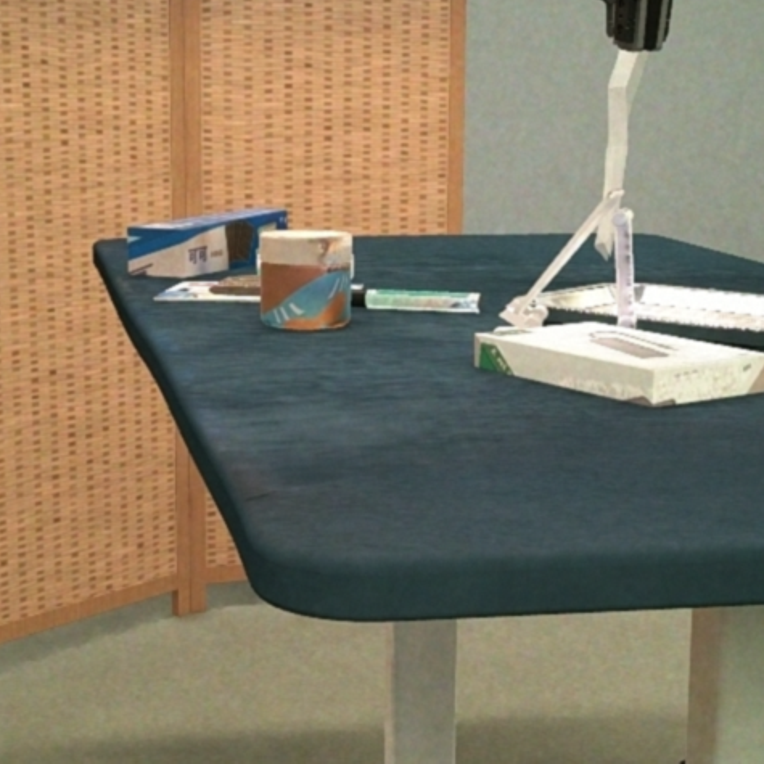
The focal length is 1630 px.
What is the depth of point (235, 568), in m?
2.848
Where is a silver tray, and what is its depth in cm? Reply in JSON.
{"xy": [716, 325], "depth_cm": 119.9}
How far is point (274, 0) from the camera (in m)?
2.702
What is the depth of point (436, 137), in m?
2.835
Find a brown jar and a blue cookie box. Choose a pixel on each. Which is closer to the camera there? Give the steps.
Brown jar: pixel (311, 293), depth ~ 126.6 cm
Blue cookie box: pixel (190, 253), depth ~ 161.5 cm
Compare the depths: 126.6 < 161.5
Answer: brown jar
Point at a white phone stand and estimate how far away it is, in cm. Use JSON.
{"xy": [517, 311], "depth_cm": 120.1}
